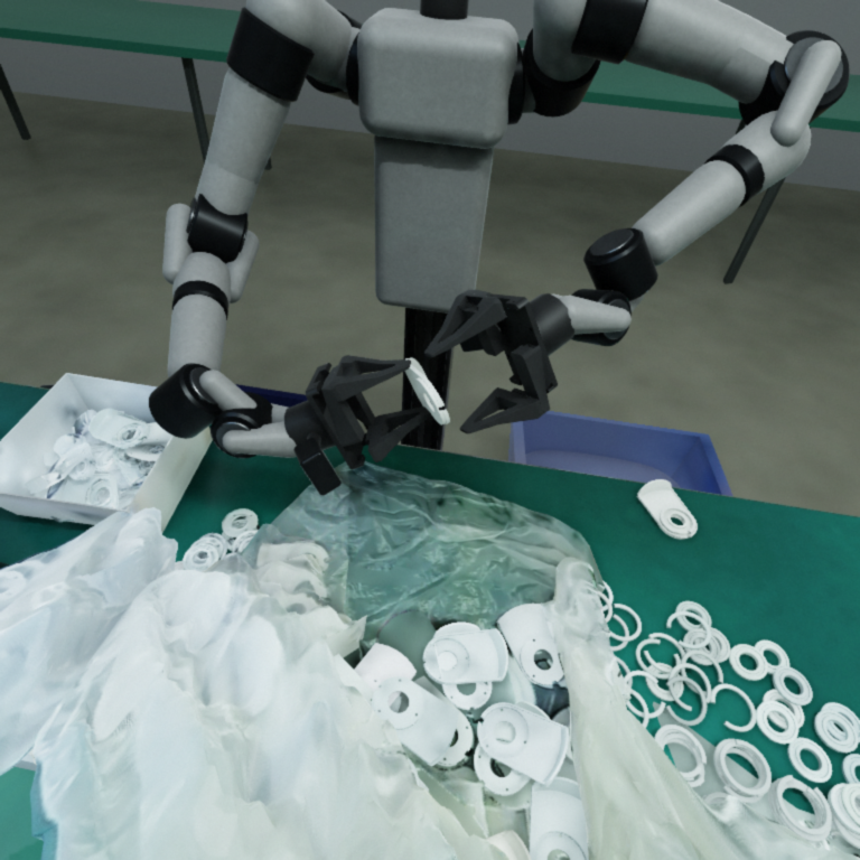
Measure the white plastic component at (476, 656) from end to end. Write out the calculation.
True size ~ 9.3 cm
Edge pixels: (423, 660), (508, 654)
Size in the image = sqrt((508 - 423)**2 + (660 - 654)**2) = 85 px
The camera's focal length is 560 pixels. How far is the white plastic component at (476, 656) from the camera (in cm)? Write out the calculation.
Distance = focal length * true size / size in the image = 560 * 9.3 / 85 = 61.3 cm
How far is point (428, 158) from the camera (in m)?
0.779
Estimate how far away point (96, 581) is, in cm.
54.1
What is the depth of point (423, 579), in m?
0.687
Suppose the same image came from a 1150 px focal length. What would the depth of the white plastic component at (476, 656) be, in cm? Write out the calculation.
Distance = focal length * true size / size in the image = 1150 * 9.3 / 85 = 125.8 cm
